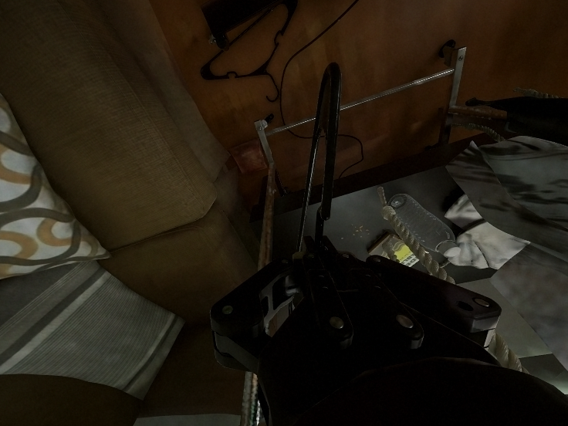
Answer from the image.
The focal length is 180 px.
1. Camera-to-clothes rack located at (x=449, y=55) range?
636 mm
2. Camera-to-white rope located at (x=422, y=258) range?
218 mm
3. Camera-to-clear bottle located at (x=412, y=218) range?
427 mm
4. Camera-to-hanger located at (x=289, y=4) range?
608 mm
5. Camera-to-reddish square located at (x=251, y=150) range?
838 mm
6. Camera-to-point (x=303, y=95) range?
755 mm
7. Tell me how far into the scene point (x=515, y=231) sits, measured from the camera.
269 mm
